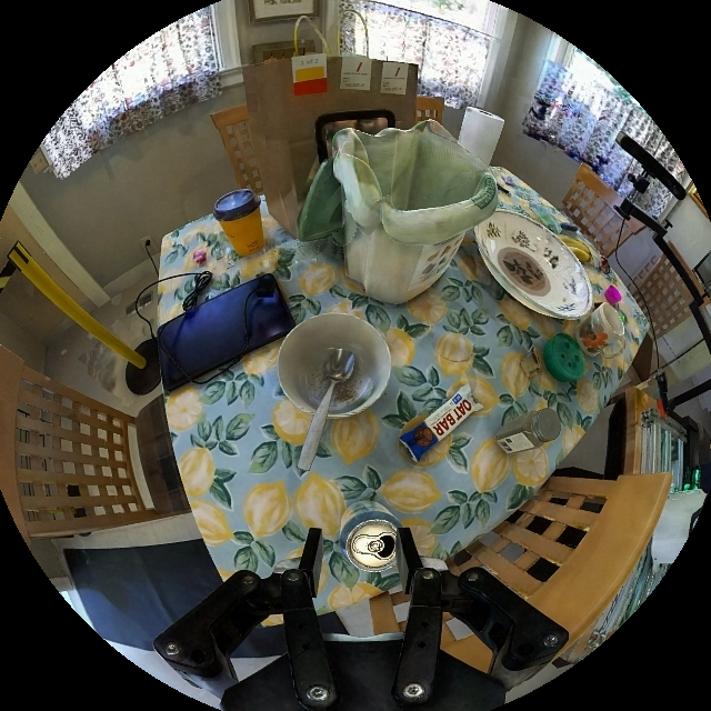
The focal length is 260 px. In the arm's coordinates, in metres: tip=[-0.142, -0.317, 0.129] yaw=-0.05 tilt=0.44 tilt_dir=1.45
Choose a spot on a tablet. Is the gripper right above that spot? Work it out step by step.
Tablet: pixel (198, 343)
Going straight down, the gripper lands at: (352, 500)
Error right in the image ~ -0.267 m
Error up in the image ~ 0.227 m
Image right, in the arm's axes = (cos(yaw), sin(yaw)) = (cos(-0.05), sin(-0.05)) = (0.999, -0.050)
Image up, in the arm's axes = (-sin(yaw), cos(yaw)) = (0.050, 0.999)
Move = error right * image right + error up * image up = -0.267 * (0.999, -0.050) + 0.227 * (0.050, 0.999) = (-0.255, 0.240) m
Target = tip + move = (-0.142, -0.317) + (-0.255, 0.240) = (-0.397, -0.077) m
Length of the move = sqrt((-0.255)**2 + 0.240**2) = 0.350 m
Lined up (within 0.02 m)? 0.350 >= 0.02, so no
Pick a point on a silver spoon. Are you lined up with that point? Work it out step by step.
Silver spoon: pixel (344, 361)
Going straight down, the gripper lands at: (352, 500)
Error right in the image ~ -0.012 m
Error up in the image ~ 0.200 m
Image right, in the arm's axes = (cos(yaw), sin(yaw)) = (cos(-0.05), sin(-0.05)) = (0.999, -0.050)
Image up, in the arm's axes = (-sin(yaw), cos(yaw)) = (0.050, 0.999)
Move = error right * image right + error up * image up = -0.012 * (0.999, -0.050) + 0.200 * (0.050, 0.999) = (-0.002, 0.200) m
Target = tip + move = (-0.142, -0.317) + (-0.002, 0.200) = (-0.144, -0.117) m
Length of the move = sqrt((-0.002)**2 + 0.200**2) = 0.200 m
Lined up (within 0.02 m)? 0.200 >= 0.02, so no
